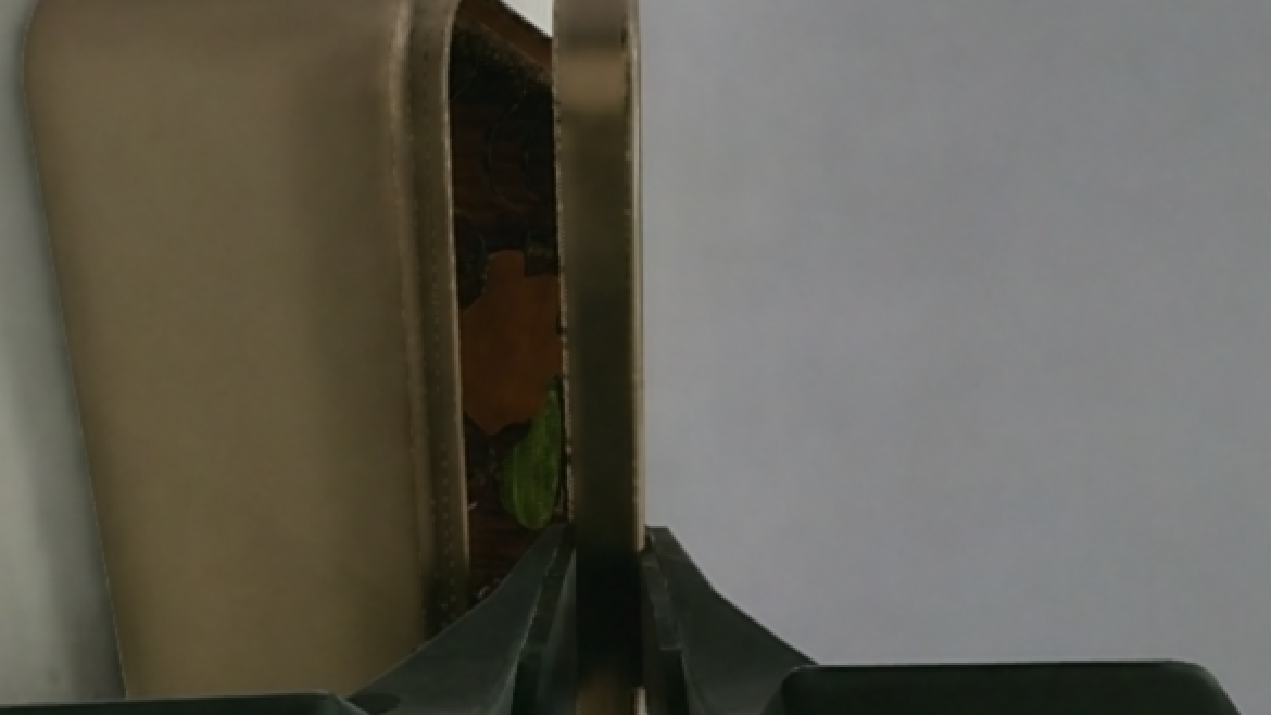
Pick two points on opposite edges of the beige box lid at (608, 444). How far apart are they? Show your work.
Real size: about 1.2 cm
Edge pixels: (567, 445), (644, 444)
Size in pixels = sqrt((644 - 567)^2 + (445 - 444)^2) = 77 px
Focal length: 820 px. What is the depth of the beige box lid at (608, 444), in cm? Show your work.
Distance = focal length * real size / size in pixels = 820 * 1.2 / 77 = 12.8 cm
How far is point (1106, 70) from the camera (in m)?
0.667
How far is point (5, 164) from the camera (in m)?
0.115
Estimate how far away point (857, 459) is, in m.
0.761
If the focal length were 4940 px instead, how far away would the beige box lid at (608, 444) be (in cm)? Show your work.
Distance = focal length * real size / size in pixels = 4940 * 1.2 / 77 = 77.0 cm
